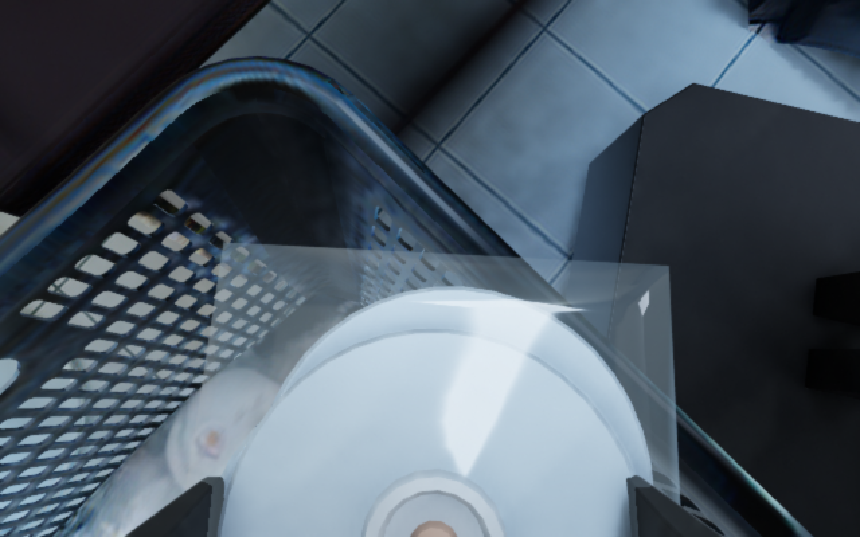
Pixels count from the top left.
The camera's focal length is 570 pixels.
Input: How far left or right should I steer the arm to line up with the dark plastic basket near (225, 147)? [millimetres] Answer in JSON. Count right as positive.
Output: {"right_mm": -81}
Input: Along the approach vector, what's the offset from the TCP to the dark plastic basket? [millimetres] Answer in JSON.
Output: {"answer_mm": 159}
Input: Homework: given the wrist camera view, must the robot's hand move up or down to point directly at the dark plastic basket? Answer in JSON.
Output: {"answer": "up"}
